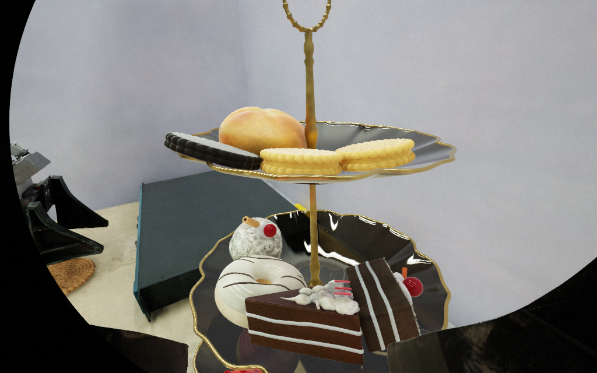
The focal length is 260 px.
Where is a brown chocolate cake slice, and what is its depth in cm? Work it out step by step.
Location: (320, 316)
Opposite edges: (248, 331), (359, 320)
Size in the image = √((359 − 248)² + (331 − 320)²) = 112 px
True size ≈ 7.1 cm
Depth = focal length × true size / size in the image = 260 × 7.1 / 112 = 16.5 cm
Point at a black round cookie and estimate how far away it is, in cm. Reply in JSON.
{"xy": [239, 156], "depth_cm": 12.6}
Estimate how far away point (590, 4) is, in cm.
17.8
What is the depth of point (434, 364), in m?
0.07
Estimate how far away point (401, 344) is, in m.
0.09
